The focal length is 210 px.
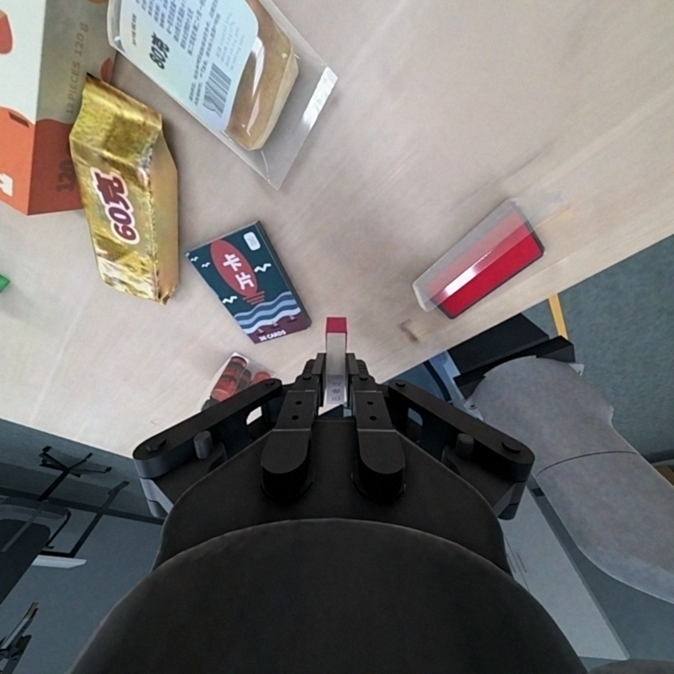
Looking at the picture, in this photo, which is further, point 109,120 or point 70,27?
point 109,120

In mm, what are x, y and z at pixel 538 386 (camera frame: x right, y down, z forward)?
(293, 72, 312)

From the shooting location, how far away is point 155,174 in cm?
18.9

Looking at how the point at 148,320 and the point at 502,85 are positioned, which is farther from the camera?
the point at 148,320

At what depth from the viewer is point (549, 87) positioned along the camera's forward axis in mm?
177

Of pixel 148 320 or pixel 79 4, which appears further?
pixel 148 320

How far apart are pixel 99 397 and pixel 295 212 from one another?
57.3cm

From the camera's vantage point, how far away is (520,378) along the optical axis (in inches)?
12.96

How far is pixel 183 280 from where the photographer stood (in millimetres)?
287

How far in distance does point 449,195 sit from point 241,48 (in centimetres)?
20.2

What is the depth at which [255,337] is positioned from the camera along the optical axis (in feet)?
1.06

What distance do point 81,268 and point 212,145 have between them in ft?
0.80

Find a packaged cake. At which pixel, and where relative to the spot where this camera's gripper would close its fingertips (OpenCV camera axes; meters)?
[232, 43], offset (-0.065, -0.207, -0.019)

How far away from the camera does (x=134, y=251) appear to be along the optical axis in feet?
0.72

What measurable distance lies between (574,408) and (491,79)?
372mm

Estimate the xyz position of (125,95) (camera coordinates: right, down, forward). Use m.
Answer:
(-0.166, -0.190, 0.168)

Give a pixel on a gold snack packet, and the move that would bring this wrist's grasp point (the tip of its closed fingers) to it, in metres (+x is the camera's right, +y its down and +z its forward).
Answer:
(133, 179), offset (-0.172, -0.157, 0.029)

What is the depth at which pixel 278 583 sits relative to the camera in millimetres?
21

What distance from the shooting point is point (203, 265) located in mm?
256
